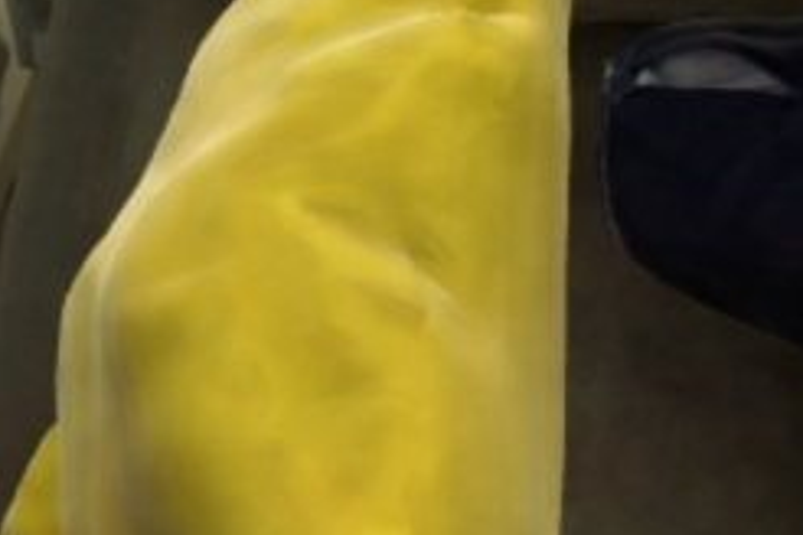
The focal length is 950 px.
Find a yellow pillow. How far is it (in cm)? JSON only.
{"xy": [243, 464], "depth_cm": 14.8}
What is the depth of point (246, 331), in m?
0.162
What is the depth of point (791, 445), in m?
0.689
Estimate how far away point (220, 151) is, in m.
0.210
